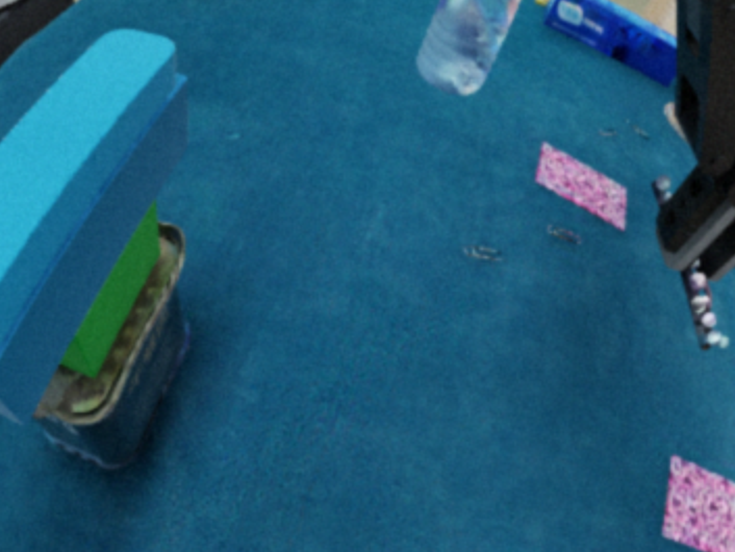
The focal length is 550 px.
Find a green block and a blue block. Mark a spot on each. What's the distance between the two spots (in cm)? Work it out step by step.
Green block: at (115, 294), depth ≈ 19.0 cm
Blue block: at (82, 171), depth ≈ 13.7 cm
Difference across the image ≈ 3.4 cm
Depth difference = 19.0 - 13.7 = 5.3 cm
Total distance = sqrt(difference across the image^2 + depth difference^2) = sqrt(3.4^2 + 5.3^2) = 6.3 cm
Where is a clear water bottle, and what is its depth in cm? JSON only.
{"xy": [461, 46], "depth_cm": 40.6}
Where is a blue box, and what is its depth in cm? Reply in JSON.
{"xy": [654, 59], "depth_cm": 54.1}
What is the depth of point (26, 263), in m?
0.12
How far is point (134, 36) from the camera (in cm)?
16.8
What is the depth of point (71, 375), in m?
0.20
